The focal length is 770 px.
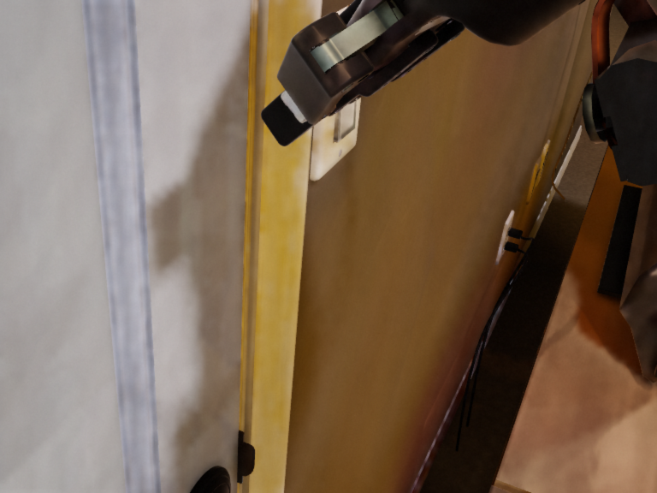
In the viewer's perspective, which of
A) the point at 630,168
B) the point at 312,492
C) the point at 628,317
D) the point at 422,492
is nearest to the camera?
the point at 630,168

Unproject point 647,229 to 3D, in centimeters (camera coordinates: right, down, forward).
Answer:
(58.7, -3.1, 142.7)

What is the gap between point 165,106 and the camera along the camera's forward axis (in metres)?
0.367

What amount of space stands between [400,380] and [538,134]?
1002mm

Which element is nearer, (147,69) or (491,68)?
(147,69)

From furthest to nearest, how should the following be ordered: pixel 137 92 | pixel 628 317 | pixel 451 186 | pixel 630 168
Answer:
pixel 628 317
pixel 451 186
pixel 137 92
pixel 630 168

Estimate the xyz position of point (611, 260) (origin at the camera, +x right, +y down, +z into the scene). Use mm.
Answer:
(616, 31, 1689)

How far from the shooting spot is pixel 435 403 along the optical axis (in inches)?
63.10

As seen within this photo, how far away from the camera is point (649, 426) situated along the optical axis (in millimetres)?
1287

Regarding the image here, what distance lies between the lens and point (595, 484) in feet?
3.853

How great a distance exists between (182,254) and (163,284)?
20 mm

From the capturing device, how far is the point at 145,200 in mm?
375

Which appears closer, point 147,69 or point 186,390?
point 147,69

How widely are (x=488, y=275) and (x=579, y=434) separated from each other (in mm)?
602

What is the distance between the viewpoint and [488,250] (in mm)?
1672

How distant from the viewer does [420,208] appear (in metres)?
0.935

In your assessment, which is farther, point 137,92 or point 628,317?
point 628,317

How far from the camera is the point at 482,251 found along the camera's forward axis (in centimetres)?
158.4

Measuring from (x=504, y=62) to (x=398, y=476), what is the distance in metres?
0.754

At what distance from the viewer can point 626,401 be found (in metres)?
1.333

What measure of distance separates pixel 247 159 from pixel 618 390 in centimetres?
109.4

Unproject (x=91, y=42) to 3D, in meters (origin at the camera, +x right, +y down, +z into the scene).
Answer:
(-0.098, -0.084, 0.320)

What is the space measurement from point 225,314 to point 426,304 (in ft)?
2.300
